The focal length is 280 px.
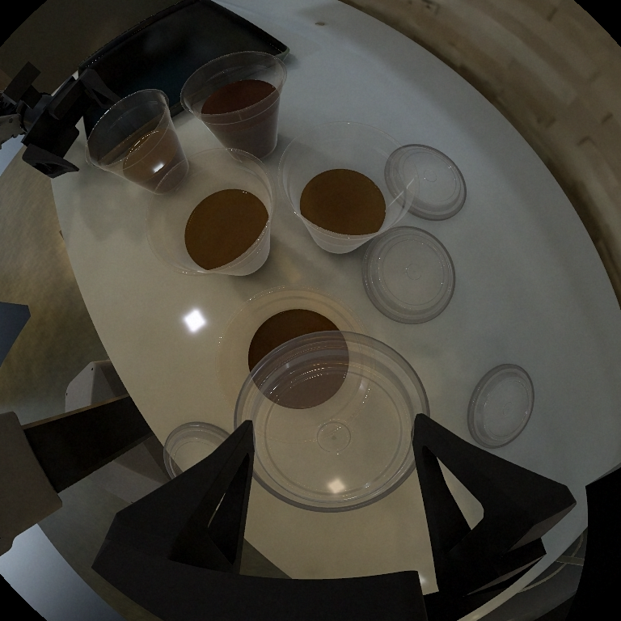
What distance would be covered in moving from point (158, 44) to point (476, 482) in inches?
26.10

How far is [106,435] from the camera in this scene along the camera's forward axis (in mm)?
422

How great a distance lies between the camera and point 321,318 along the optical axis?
0.195 metres

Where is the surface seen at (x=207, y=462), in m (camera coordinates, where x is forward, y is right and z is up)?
(0.076, -0.033, -0.048)

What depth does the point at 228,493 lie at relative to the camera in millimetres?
92

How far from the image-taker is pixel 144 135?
0.727 feet

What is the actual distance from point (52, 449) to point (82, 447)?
0.072 meters

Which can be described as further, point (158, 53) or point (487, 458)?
point (158, 53)

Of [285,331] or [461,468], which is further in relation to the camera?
[285,331]

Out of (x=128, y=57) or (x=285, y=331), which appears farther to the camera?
(x=128, y=57)

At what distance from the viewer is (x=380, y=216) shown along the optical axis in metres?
0.208

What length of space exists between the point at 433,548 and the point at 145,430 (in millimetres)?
675

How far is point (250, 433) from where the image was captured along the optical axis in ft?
0.358

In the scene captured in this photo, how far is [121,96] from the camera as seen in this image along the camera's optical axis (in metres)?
0.276

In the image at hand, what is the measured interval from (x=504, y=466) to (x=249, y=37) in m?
0.540

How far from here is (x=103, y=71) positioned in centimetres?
28.7

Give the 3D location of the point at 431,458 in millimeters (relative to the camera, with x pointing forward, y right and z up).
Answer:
(99, 51, -62)

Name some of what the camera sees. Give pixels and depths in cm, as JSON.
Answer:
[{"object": "clear plastic lid", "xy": [356, 380], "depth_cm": 11.6}]
